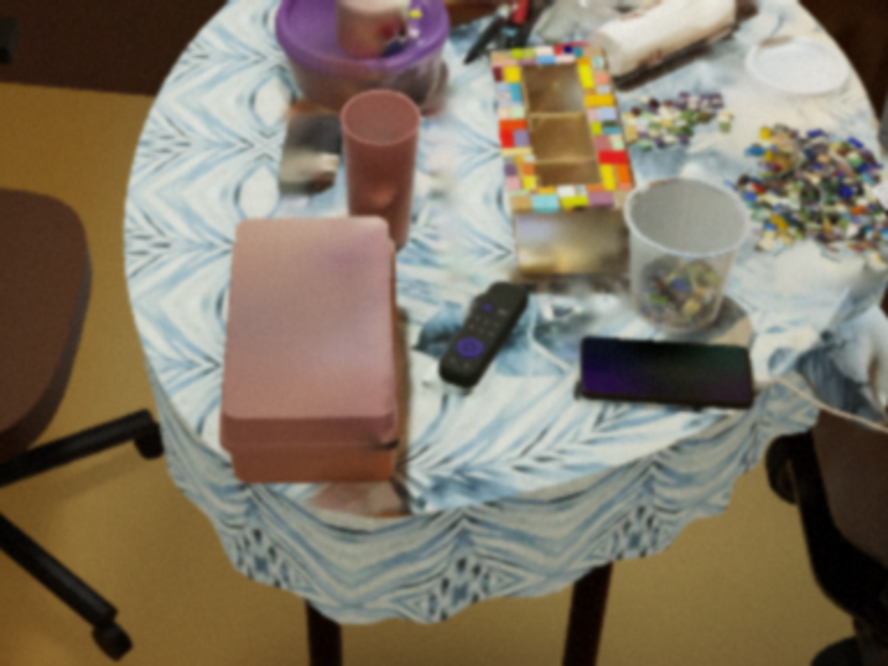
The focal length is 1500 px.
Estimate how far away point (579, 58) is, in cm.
162.9
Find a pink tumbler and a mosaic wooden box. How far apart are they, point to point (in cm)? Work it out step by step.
Pink tumbler: at (378, 169), depth ~ 143.7 cm
Mosaic wooden box: at (560, 130), depth ~ 160.3 cm
Offset across the image ~ 20.1 cm
Depth offset = 160.3 - 143.7 = 16.6 cm
Straight-line distance = sqrt(offset across the image**2 + depth offset**2) = sqrt(20.1**2 + 16.6**2) = 26.1 cm
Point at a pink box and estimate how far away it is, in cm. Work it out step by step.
Location: (280, 366)
Edge pixels: (224, 350), (397, 350)
Apparent size = 397 - 224 = 173 px
Physical size ~ 15.1 cm
Distance = focal length * physical size / apparent size = 1500 * 15.1 / 173 = 130.9 cm
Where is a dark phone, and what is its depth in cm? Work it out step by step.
Location: (692, 385)
Edge pixels: (580, 367), (751, 378)
Apparent size = sqrt((751 - 580)**2 + (378 - 367)**2) = 171 px
Physical size ~ 15.9 cm
Distance = focal length * physical size / apparent size = 1500 * 15.9 / 171 = 139.5 cm
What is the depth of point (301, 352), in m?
1.311
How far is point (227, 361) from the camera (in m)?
1.302
